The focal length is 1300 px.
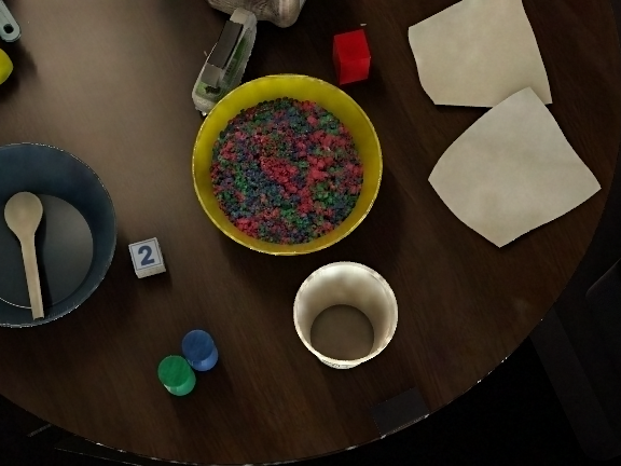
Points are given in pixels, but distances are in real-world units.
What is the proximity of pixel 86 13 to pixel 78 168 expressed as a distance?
0.622 feet

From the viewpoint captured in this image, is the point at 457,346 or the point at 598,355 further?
the point at 598,355

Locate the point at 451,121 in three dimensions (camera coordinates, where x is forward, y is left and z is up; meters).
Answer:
(1.277, -0.138, 0.109)

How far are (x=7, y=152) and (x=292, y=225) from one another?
276 millimetres

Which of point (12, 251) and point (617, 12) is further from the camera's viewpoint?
point (617, 12)

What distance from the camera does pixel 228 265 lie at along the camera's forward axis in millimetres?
1240

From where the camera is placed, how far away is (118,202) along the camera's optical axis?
125.6cm

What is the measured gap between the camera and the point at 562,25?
1.303 m

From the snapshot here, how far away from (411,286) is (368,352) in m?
0.077

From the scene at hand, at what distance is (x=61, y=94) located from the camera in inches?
50.55

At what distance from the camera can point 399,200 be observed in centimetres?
125.7

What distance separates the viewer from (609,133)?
4.181ft

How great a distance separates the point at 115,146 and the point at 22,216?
0.114 meters

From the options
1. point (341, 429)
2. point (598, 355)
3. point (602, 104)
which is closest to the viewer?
point (341, 429)

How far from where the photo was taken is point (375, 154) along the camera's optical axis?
47.47 inches

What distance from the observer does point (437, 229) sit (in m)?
1.250

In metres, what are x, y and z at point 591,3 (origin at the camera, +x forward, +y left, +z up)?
(1.309, -0.282, 0.230)

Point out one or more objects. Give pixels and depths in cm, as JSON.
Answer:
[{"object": "yellow bowl", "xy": [288, 84], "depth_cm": 122.7}, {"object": "white printed paper cup", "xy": [344, 306], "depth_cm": 122.5}, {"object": "gravel", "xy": [243, 220], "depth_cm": 121.4}, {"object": "scrub brush", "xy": [230, 53], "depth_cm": 122.6}]
